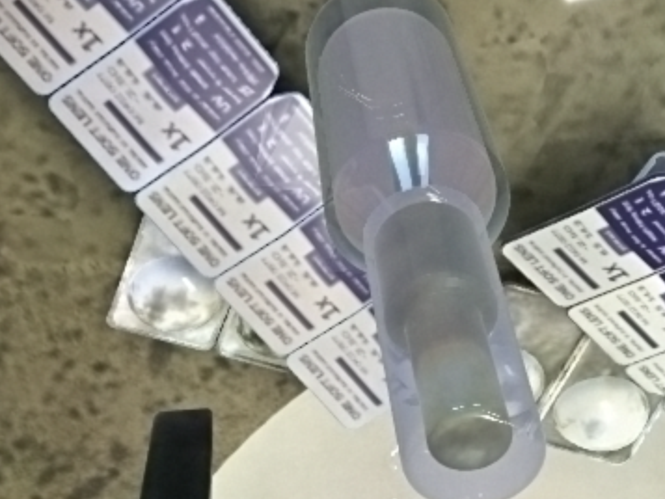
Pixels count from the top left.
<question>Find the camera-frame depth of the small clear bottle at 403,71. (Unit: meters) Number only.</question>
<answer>0.235</answer>
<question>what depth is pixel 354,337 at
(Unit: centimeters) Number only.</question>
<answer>31.3</answer>
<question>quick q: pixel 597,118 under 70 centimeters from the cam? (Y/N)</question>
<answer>Y.</answer>
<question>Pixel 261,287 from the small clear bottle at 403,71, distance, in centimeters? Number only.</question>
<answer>8.5</answer>
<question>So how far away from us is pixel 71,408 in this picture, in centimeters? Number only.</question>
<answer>33.8</answer>
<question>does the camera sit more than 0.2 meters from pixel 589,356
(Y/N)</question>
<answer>Y.</answer>
